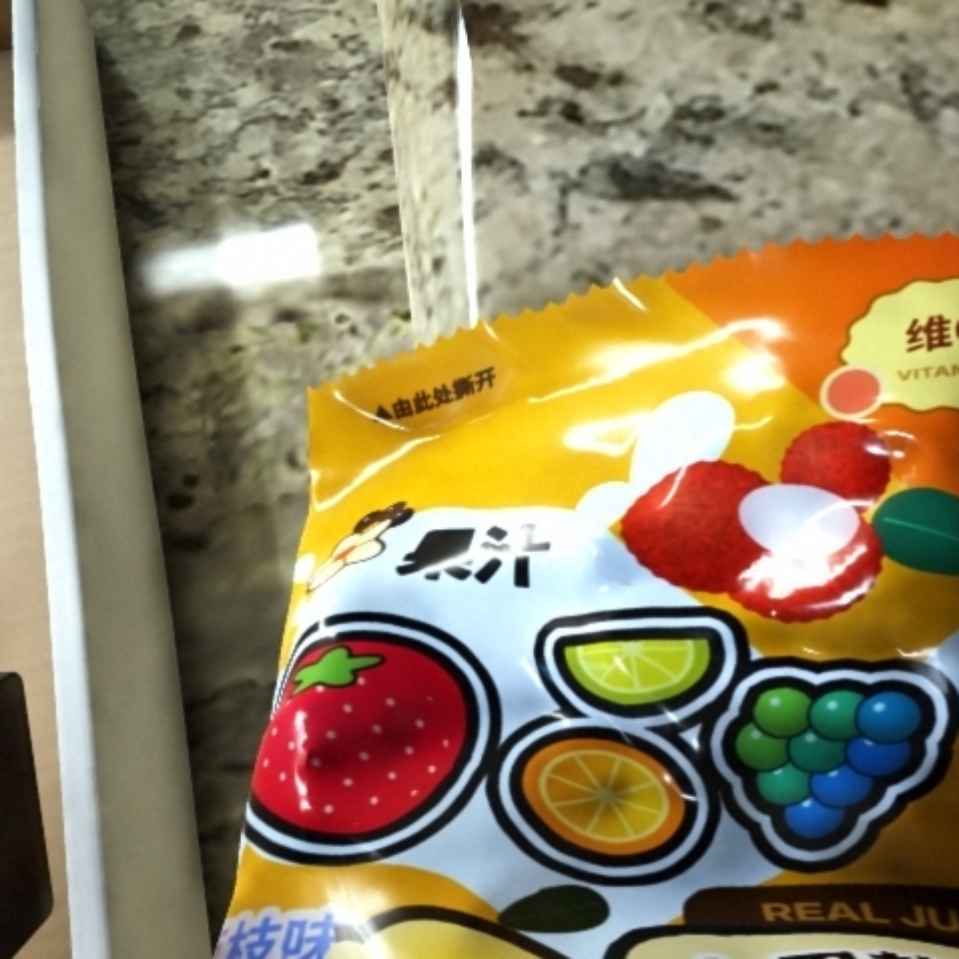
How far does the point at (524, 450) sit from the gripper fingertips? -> Approximately 0.032 metres
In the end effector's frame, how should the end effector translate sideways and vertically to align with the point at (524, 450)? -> Left by 0.007 metres / up by 0.023 metres
